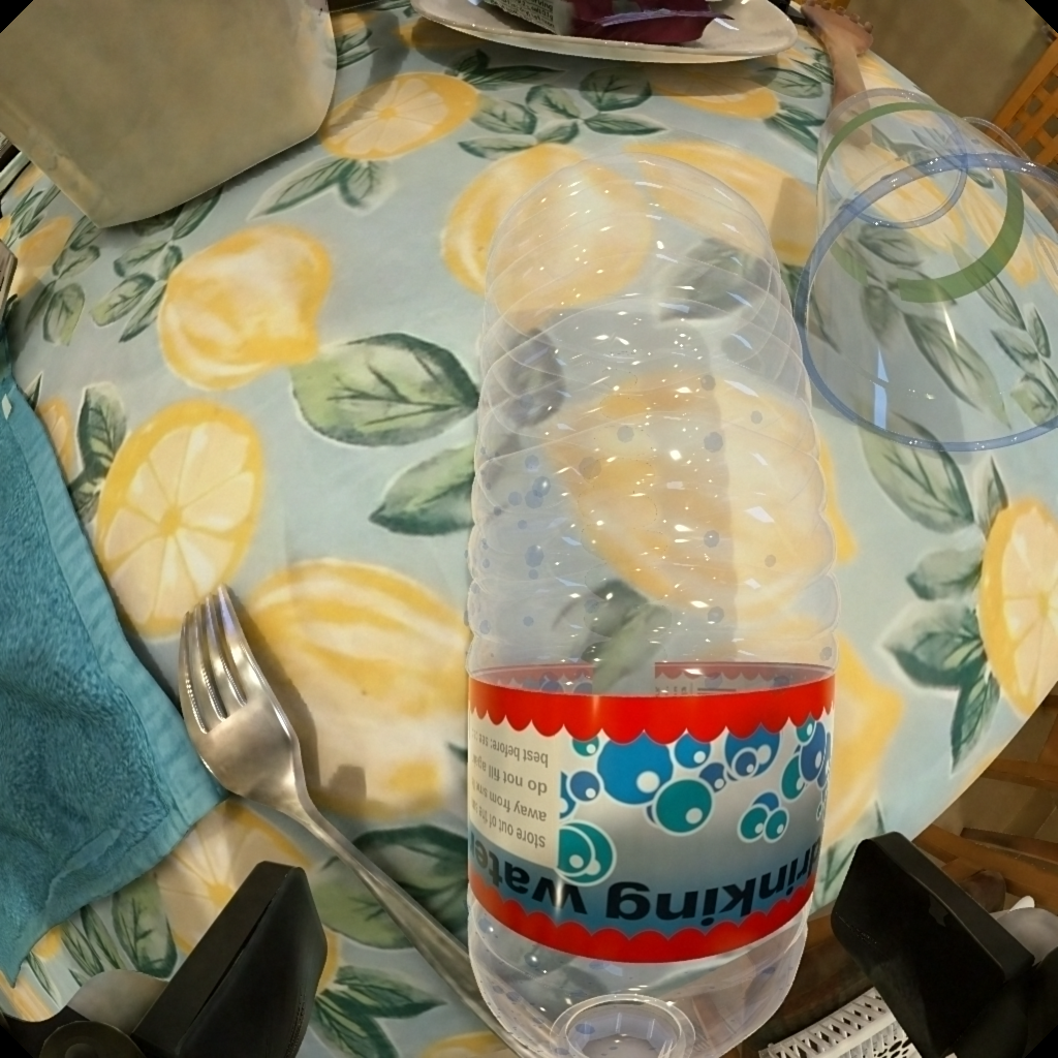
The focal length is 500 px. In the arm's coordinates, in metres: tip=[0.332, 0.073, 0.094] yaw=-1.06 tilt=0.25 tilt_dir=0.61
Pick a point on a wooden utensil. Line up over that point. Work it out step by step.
Wooden utensil: at (845, 80)
Spot straight below the gripper: (575, 805)
Gap right in the picture: about 0.172 m
Gap up in the picture: about 0.327 m
Picture right, in the arm's axes = (cos(yaw), sin(yaw)) = (cos(-1.06), sin(-1.06)) = (0.489, -0.872)
Picture up, in the arm's axes = (-sin(yaw), cos(yaw)) = (0.872, 0.489)
Move = gap right * picture right + gap up * picture up = 0.172 * (0.489, -0.872) + 0.327 * (0.872, 0.489) = (0.369, 0.010) m
Goal = tip + move = (0.332, 0.073) + (0.369, 0.010) = (0.701, 0.083) m
Length of the move = sqrt(0.369^2 + 0.010^2) = 0.369 m
Lined up to begin with (within 0.02 m)? 0.369 >= 0.02, so no
